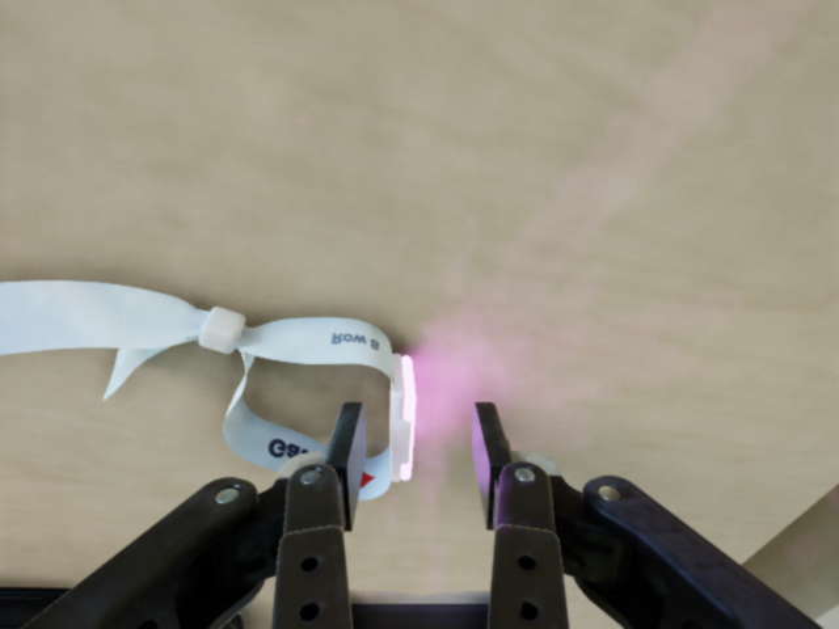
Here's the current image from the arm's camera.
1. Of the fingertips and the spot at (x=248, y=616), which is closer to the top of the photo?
The fingertips are closer to the top edge than the spot at (x=248, y=616).
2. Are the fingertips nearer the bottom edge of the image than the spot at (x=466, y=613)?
No.
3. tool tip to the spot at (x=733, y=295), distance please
About 117 mm.
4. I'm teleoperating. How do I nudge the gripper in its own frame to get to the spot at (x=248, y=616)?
Looks like 97 mm to the left, 153 mm down and 47 mm forward.
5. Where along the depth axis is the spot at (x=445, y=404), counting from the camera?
It's 164 mm away.
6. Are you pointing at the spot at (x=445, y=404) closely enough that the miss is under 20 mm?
yes
